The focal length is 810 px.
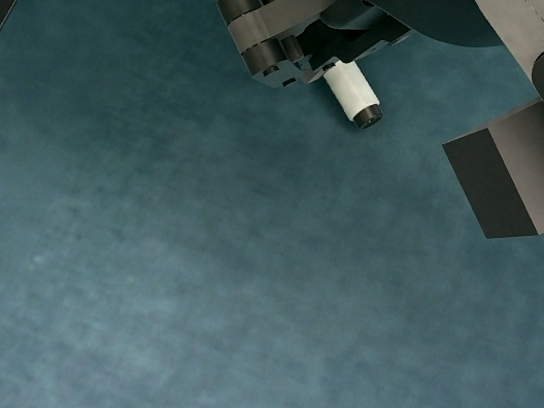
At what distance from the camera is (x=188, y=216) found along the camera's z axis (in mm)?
342

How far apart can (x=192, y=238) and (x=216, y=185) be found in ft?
0.083

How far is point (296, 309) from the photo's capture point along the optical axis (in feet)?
1.101

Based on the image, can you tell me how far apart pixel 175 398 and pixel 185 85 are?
135 mm

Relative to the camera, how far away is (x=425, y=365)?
0.334 m

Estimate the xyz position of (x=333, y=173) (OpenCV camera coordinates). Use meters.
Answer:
(0.027, -0.013, 0.353)

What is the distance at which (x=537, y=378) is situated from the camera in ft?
1.102

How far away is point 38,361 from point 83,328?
0.021 meters

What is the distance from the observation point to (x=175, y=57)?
0.362m

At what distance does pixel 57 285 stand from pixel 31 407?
0.048 meters

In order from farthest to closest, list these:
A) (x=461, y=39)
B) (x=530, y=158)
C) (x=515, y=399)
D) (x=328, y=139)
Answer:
(x=328, y=139) → (x=515, y=399) → (x=461, y=39) → (x=530, y=158)

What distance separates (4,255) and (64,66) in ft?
0.282

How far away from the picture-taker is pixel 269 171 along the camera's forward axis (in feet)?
1.152

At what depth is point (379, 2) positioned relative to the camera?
0.689ft

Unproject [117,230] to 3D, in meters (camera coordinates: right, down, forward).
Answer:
(-0.064, 0.011, 0.338)

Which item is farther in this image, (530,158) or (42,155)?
(42,155)

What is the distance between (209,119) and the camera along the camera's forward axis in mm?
356

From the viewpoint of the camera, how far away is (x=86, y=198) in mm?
341

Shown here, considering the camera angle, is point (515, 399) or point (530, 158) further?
point (515, 399)

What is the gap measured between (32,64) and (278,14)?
0.162 m

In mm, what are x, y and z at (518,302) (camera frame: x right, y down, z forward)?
(107, 43, 344)

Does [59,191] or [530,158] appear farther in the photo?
[59,191]

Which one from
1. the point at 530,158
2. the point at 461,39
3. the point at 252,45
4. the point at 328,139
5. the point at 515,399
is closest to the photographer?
the point at 530,158
